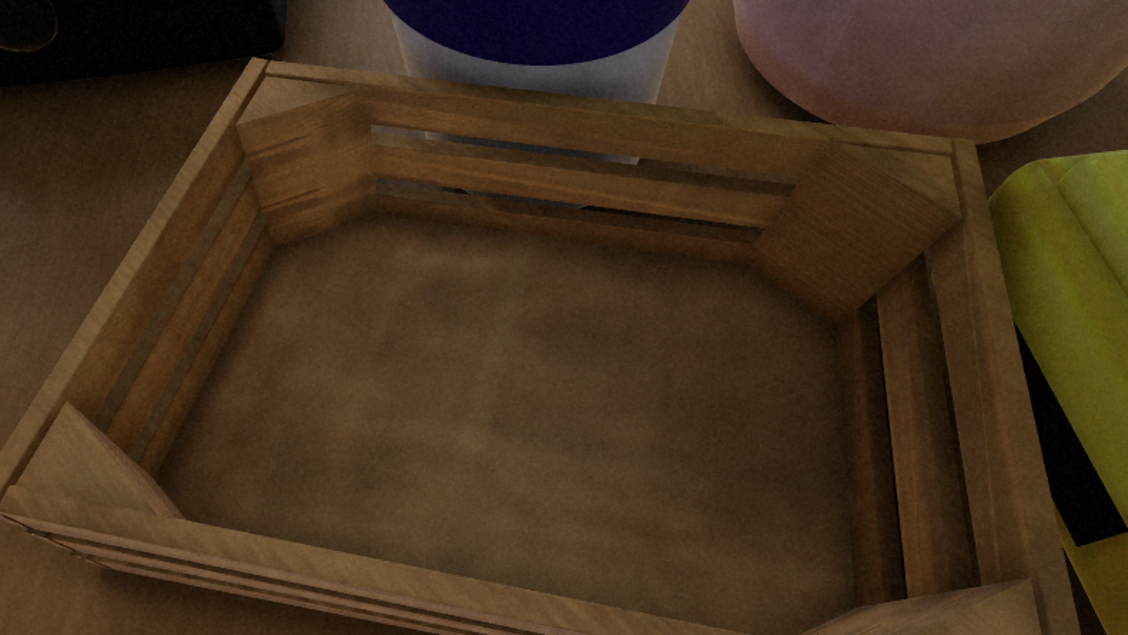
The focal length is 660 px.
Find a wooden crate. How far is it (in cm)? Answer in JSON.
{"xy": [335, 448], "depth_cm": 16.1}
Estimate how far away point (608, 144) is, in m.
0.154
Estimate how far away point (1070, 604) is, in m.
0.098
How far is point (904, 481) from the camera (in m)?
0.135
